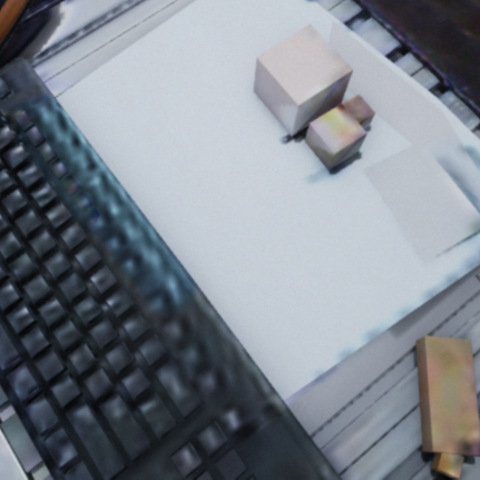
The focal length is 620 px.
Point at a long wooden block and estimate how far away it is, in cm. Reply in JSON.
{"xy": [447, 431], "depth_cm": 37.2}
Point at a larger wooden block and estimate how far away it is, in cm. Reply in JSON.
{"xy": [313, 78], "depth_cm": 44.4}
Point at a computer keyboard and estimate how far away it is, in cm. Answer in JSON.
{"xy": [13, 228], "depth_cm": 43.9}
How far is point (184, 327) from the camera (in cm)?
39.9
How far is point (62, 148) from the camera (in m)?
0.45
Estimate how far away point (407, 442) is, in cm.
39.0
